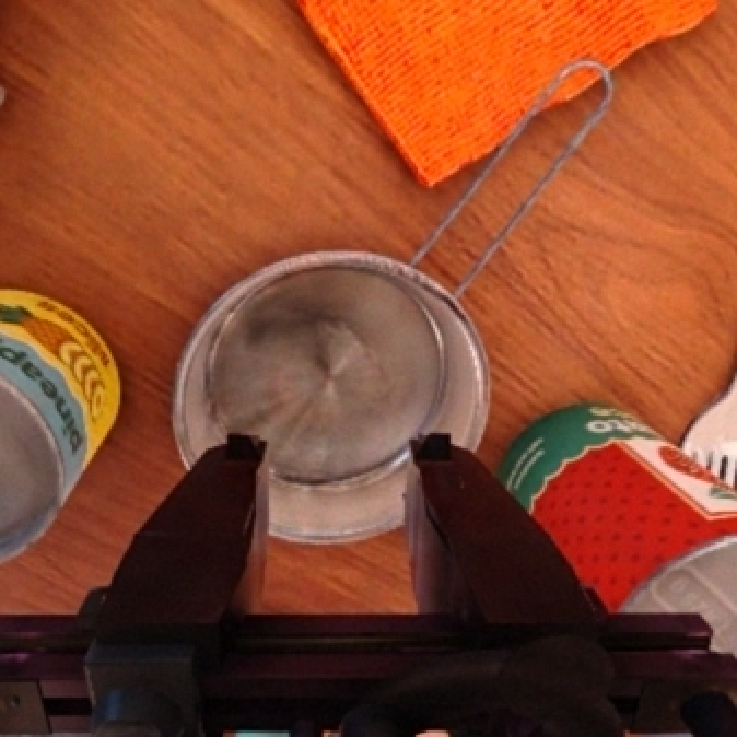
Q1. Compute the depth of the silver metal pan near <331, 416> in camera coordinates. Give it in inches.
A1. 7.9in

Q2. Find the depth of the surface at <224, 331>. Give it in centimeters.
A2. 18.2cm

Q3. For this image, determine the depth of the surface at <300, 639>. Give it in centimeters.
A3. 7.1cm

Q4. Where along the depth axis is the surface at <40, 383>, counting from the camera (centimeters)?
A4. 13.5cm

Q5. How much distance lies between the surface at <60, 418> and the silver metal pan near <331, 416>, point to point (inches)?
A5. 3.6in

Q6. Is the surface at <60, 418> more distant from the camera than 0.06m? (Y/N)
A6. Y

